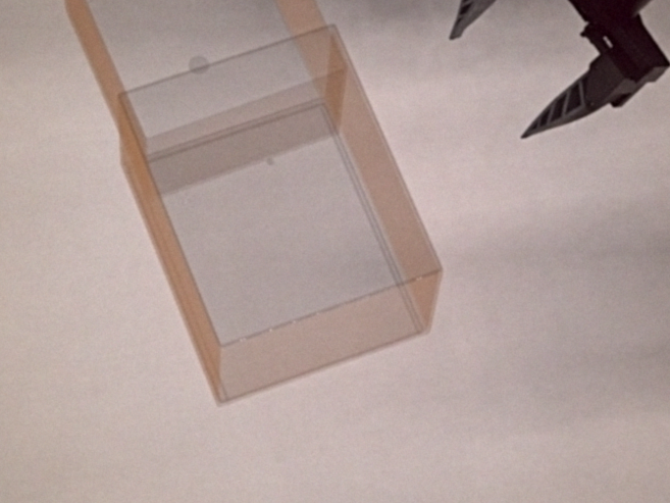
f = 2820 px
Query: Depth reading at the clear plastic box located at x=251, y=212 in centimeters? Just the number.
Result: 181
Query: Is pixel x=565, y=345 in excess of 290 centimetres from the lens?
Result: No.
Query: Estimate the camera's range to pixel x=75, y=310. (Unit: centimeters) Just the number.
Result: 190
Query: How much distance separates the camera from pixel x=331, y=412 in centimeters? Just the number.
Result: 188
Query: What's the 3D distance the clear plastic box located at x=251, y=212 to pixel x=383, y=119 in centimeters? Just the number.
Result: 19
